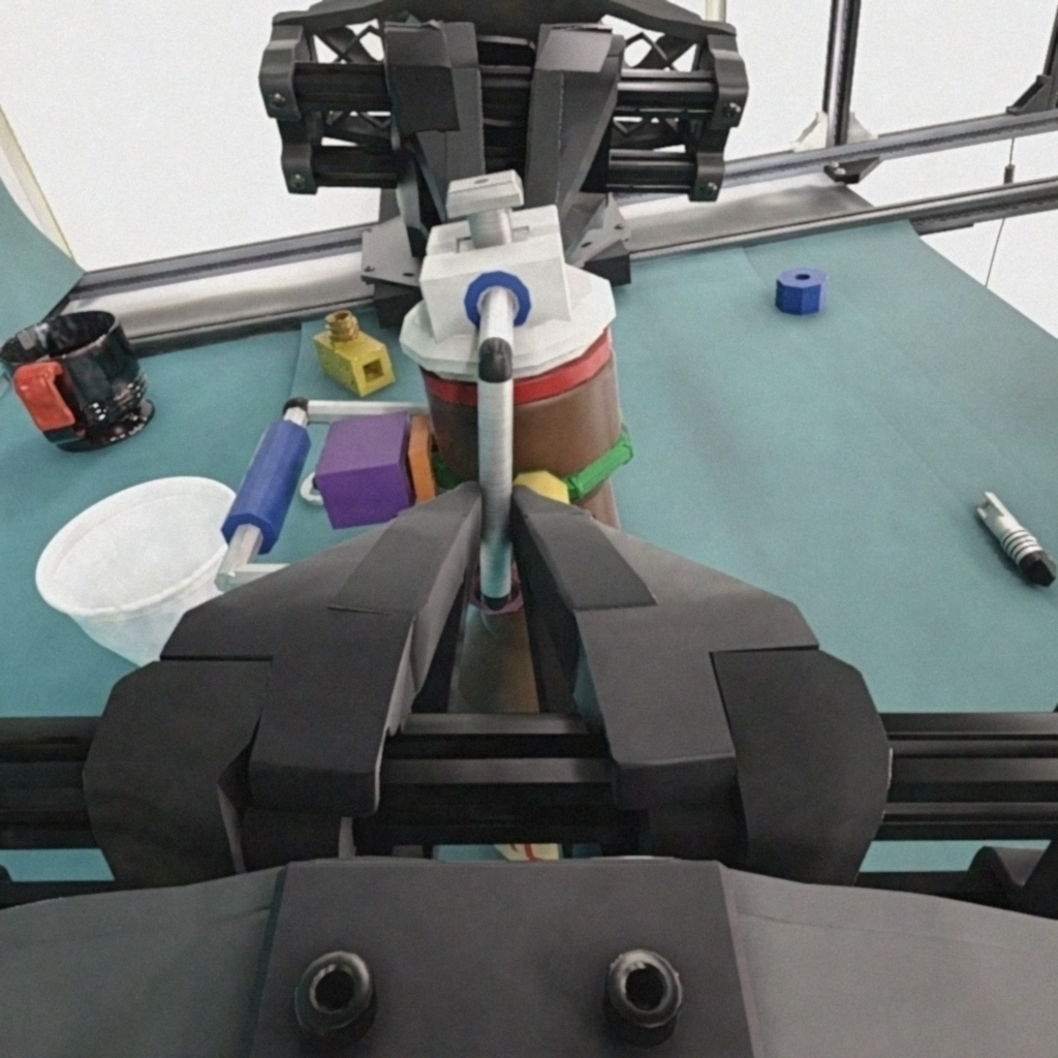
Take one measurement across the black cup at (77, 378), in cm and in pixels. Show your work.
Actual size ~ 9.7 cm
Endpoints: (48, 318), (110, 446)
Size in the image = sqrt((110 - 48)**2 + (446 - 318)**2) = 142 px
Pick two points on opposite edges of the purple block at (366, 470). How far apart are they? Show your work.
Actual size ~ 2.1 cm
Endpoints: (314, 478), (404, 465)
Size in the image = sqrt((404 - 314)**2 + (478 - 465)**2) = 91 px
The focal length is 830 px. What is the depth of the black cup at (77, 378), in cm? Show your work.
Distance from the camera = focal length * actual size / size in the image = 830 * 9.7 / 142 = 56.7 cm
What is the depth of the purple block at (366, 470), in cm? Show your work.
Distance from the camera = focal length * actual size / size in the image = 830 * 2.1 / 91 = 19.2 cm
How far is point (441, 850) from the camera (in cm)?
28.6
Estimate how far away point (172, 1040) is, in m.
0.051
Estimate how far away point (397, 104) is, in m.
0.241
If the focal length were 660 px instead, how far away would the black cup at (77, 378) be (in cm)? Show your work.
Distance from the camera = focal length * actual size / size in the image = 660 * 9.7 / 142 = 45.1 cm
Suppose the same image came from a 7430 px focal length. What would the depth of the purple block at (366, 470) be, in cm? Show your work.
Distance from the camera = focal length * actual size / size in the image = 7430 * 2.1 / 91 = 171.5 cm
